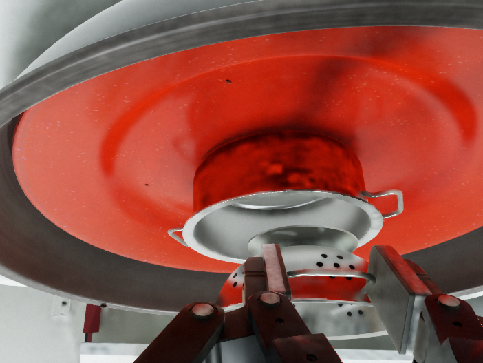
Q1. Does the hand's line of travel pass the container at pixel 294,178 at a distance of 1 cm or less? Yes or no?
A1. No

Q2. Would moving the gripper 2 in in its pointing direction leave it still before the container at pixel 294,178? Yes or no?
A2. No

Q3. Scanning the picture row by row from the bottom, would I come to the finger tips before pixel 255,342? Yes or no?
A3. No

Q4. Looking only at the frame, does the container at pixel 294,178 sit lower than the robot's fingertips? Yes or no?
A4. No

